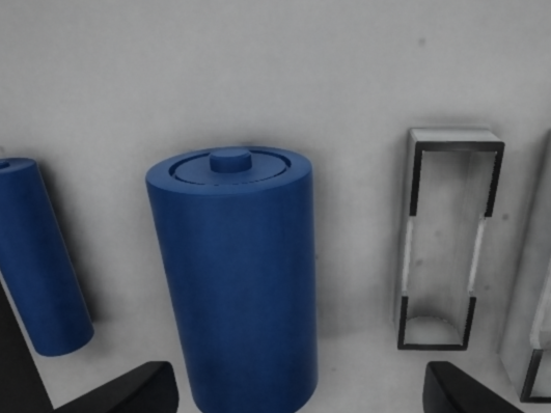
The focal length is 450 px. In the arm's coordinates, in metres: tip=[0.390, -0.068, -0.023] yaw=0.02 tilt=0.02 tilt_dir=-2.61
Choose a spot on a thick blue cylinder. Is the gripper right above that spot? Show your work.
Thick blue cylinder: pixel (252, 292)
Going straight down, the gripper lands at: (307, 316)
Gap right in the picture ≈ -0.010 m
Gap up in the picture ≈ 0.011 m
Picture right, in the arm's axes = (cos(yaw), sin(yaw)) = (cos(0.02), sin(0.02)) = (1.000, 0.020)
Picture up, in the arm's axes = (-sin(yaw), cos(yaw)) = (-0.020, 1.000)
Move = gap right · picture right + gap up · picture up = -0.010 · (1.000, 0.020) + 0.011 · (-0.020, 1.000) = (-0.010, 0.011) m
New position = tip + move = (0.390, -0.068) + (-0.010, 0.011) = (0.380, -0.057) m
Distance to move = √((-0.010)² + 0.011²) = 0.015 m
Lined up (within 0.02 m)? 0.015 < 0.02, so yes
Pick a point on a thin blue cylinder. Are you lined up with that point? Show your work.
Thin blue cylinder: pixel (48, 296)
Going straight down, the gripper lands at: (307, 316)
Gap right in the picture ≈ -0.065 m
Gap up in the picture ≈ -0.003 m
Picture right, in the arm's axes = (cos(yaw), sin(yaw)) = (cos(0.02), sin(0.02)) = (1.000, 0.020)
Picture up, in the arm's axes = (-sin(yaw), cos(yaw)) = (-0.020, 1.000)
Move = gap right · picture right + gap up · picture up = -0.065 · (1.000, 0.020) + (-0.003) · (-0.020, 1.000) = (-0.065, -0.004) m
New position = tip + move = (0.390, -0.068) + (-0.065, -0.004) = (0.325, -0.072) m
Distance to move = √((-0.065)² + (-0.004)²) = 0.065 m
Lined up (within 0.02 m)? 0.065 ≥ 0.02, so no
